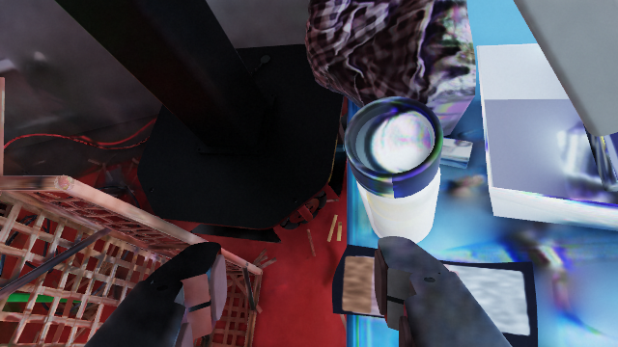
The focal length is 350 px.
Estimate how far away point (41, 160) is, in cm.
141.7
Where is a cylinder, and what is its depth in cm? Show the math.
Position in the image: (374, 146)
Endpoints: (393, 96), (393, 198)
Span in the image = 198 - 96 = 102 px
True span ≈ 8.4 cm
Distance = focal length · true span / span in the image = 350 · 8.4 / 102 = 28.8 cm
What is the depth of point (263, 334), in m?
0.896
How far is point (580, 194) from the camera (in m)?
0.398
